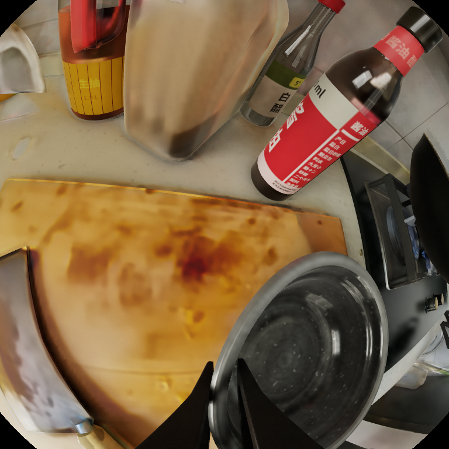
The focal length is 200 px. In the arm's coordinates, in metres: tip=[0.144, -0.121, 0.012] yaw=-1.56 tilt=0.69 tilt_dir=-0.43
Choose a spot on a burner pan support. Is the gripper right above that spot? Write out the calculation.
Burner pan support: at (409, 276)
Where the gripper would land: (205, 348)
Error right in the picture ~ 0.322 m
Error up in the picture ~ 0.043 m
Picture right, in the arm's axes = (cos(yaw), sin(yaw)) = (cos(-1.56), sin(-1.56)) = (0.011, -1.000)
Picture up, in the arm's axes = (-sin(yaw), cos(yaw)) = (1.000, 0.011)
Move = error right * picture right + error up * picture up = 0.322 * (0.011, -1.000) + 0.043 * (1.000, 0.011) = (0.047, -0.322) m
Goal = tip + move = (0.144, -0.121) + (0.047, -0.322) = (0.191, -0.443) m
Distance to move = sqrt(0.047**2 + (-0.322)**2) = 0.325 m
Lined up (within 0.02 m)? 0.325 >= 0.02, so no
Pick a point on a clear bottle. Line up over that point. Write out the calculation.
Clear bottle: at (282, 84)
Where the gripper would land: (205, 348)
Error right in the picture ~ 0.073 m
Error up in the picture ~ 0.286 m
Picture right, in the arm's axes = (cos(yaw), sin(yaw)) = (cos(-1.56), sin(-1.56)) = (0.011, -1.000)
Picture up, in the arm's axes = (-sin(yaw), cos(yaw)) = (1.000, 0.011)
Move = error right * picture right + error up * picture up = 0.073 * (0.011, -1.000) + 0.286 * (1.000, 0.011) = (0.287, -0.070) m
Goal = tip + move = (0.144, -0.121) + (0.287, -0.070) = (0.431, -0.191) m
Distance to move = sqrt(0.287**2 + (-0.070)**2) = 0.295 m
Lined up before the move (within 0.02 m)? 0.295 >= 0.02, so no
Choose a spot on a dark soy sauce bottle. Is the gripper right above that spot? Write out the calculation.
Dark soy sauce bottle: at (329, 113)
Where the gripper would land: (205, 348)
Error right in the picture ~ 0.062 m
Error up in the picture ~ 0.164 m
Picture right, in the arm's axes = (cos(yaw), sin(yaw)) = (cos(-1.56), sin(-1.56)) = (0.011, -1.000)
Picture up, in the arm's axes = (-sin(yaw), cos(yaw)) = (1.000, 0.011)
Move = error right * picture right + error up * picture up = 0.062 * (0.011, -1.000) + 0.164 * (1.000, 0.011) = (0.165, -0.060) m
Goal = tip + move = (0.144, -0.121) + (0.165, -0.060) = (0.309, -0.181) m
Distance to move = sqrt(0.165**2 + (-0.060)**2) = 0.176 m
Lined up (within 0.02 m)? 0.176 >= 0.02, so no
